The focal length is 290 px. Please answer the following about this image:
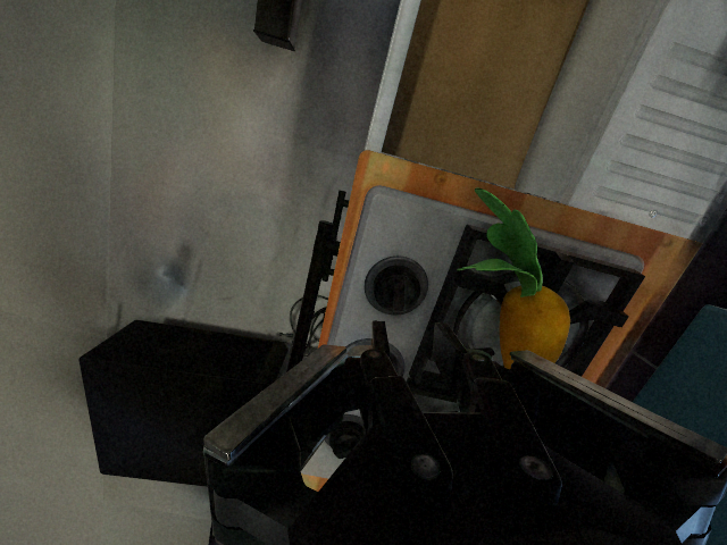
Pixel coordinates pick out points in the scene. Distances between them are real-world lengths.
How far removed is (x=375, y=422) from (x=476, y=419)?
0.032 meters

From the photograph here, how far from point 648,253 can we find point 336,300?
0.255 meters

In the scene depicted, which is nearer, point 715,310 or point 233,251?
point 715,310

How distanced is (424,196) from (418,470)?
0.188 metres

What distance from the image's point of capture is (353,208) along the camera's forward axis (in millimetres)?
224

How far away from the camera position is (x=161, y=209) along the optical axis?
30.96 inches

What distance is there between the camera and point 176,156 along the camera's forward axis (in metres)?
0.741

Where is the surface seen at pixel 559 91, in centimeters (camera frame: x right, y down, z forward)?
(18.4, -17.0, 27.6)

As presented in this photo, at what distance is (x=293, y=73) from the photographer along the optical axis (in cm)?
68.1

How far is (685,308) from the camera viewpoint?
9.23 inches

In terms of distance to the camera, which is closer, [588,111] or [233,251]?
[588,111]

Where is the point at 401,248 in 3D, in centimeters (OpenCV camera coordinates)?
(2.8, -1.8, 21.9)

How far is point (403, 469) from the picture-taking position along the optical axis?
0.067 m

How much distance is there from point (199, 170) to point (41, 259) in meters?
0.547

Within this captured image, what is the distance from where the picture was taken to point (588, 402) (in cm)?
9.5

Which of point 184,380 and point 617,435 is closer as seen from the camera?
point 617,435

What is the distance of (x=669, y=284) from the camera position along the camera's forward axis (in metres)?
0.245
